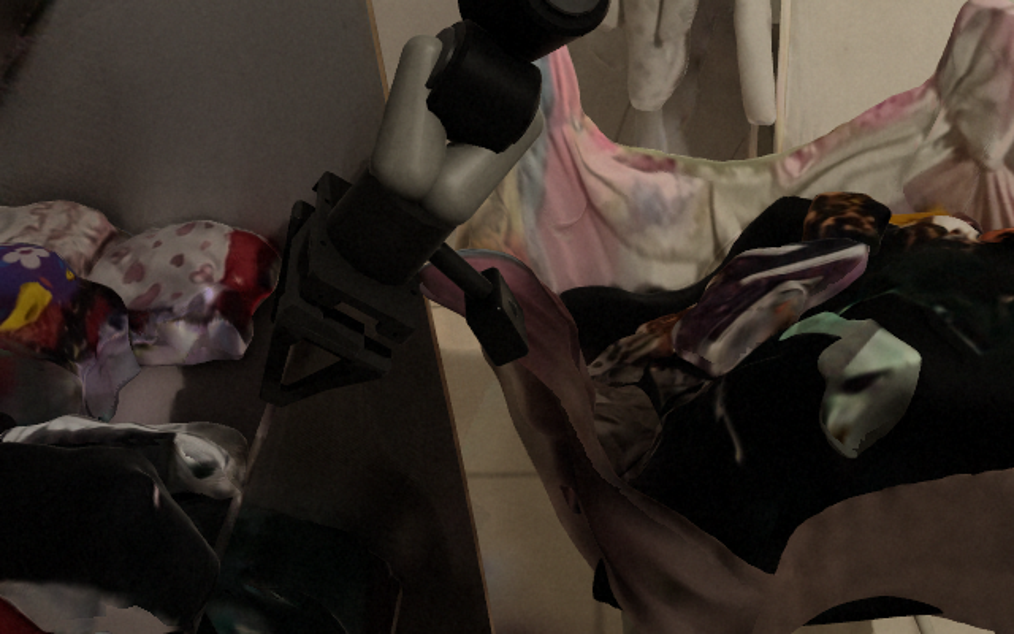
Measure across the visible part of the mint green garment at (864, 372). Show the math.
True size ≈ 8.8 cm
Endpoints: (824, 391), (914, 349)
Size in pixels = √((914 − 824)² + (391 − 349)²) = 99 px
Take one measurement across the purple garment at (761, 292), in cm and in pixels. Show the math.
True size ≈ 19.9 cm
Endpoints: (676, 354), (838, 237)
Size in pixels = √((838 − 676)² + (354 − 237)²) = 200 px
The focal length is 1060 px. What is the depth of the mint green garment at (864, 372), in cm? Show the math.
Distance from the camera = focal length × true size ÷ size in pixels = 1060 × 8.8 ÷ 99 = 94.2 cm
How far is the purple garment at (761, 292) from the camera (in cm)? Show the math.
Distance from the camera = focal length × true size ÷ size in pixels = 1060 × 19.9 ÷ 200 = 105.5 cm
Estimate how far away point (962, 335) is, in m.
0.94
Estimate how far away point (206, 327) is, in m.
0.77
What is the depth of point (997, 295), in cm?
97.0
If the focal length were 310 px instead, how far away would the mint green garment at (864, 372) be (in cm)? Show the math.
Distance from the camera = focal length × true size ÷ size in pixels = 310 × 8.8 ÷ 99 = 27.6 cm
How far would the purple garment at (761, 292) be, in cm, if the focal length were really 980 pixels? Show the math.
Distance from the camera = focal length × true size ÷ size in pixels = 980 × 19.9 ÷ 200 = 97.5 cm
